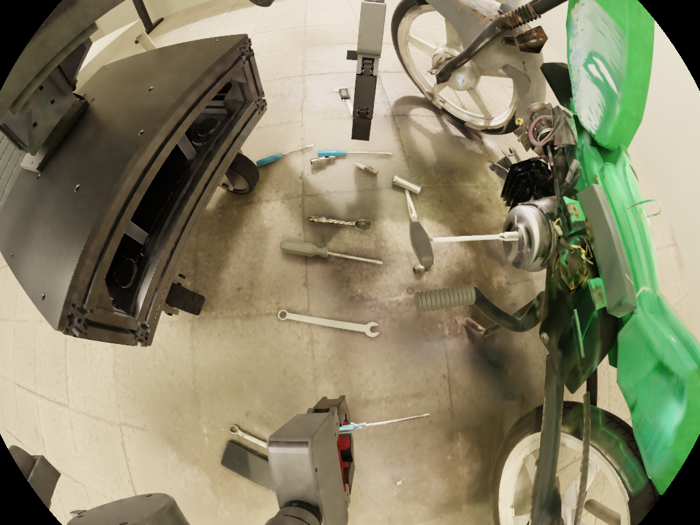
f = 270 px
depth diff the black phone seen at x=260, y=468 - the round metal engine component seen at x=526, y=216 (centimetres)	11
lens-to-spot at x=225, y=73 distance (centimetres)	32
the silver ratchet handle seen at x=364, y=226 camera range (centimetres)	62
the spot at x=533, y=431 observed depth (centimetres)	35
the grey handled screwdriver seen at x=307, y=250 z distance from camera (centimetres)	60
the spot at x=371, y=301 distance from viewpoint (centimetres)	59
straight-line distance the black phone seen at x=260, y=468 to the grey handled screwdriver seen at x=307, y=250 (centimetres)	52
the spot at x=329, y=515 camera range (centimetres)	19
